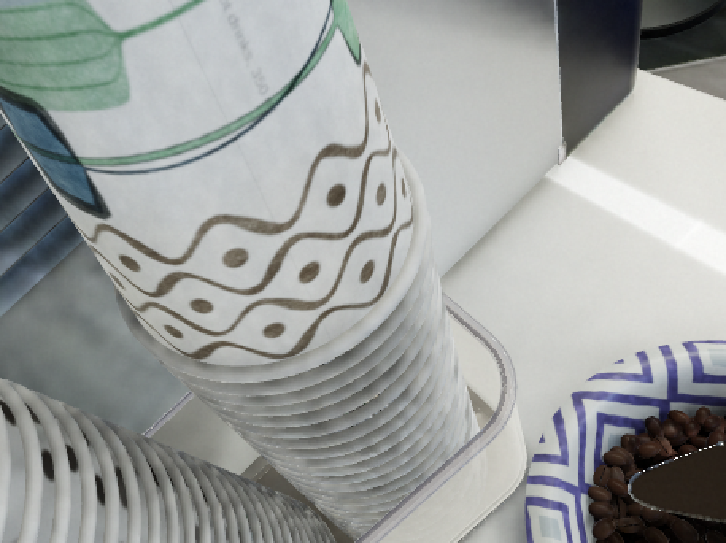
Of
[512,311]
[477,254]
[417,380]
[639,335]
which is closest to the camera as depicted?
[417,380]

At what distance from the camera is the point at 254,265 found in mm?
120

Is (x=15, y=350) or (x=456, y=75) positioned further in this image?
(x=456, y=75)

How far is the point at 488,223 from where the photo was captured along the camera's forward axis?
0.376 m

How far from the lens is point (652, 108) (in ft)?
1.308

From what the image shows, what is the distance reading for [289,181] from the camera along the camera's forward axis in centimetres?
11.1

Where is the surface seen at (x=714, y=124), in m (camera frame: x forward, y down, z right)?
(0.382, -0.082, 0.194)

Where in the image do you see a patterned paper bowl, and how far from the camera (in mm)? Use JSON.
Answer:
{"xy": [559, 475], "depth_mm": 272}

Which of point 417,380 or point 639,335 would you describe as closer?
point 417,380

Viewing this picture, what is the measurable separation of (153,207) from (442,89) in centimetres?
20.2

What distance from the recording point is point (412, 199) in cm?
16.5

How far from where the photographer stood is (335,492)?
23.1cm

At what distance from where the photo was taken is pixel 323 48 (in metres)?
0.105

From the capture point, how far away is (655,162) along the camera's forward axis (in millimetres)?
379

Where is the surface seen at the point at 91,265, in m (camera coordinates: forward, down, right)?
(0.205, -0.002, -0.094)

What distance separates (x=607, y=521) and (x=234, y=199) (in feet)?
0.789

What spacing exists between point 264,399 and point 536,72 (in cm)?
23.8

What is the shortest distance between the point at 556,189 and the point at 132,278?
312 millimetres
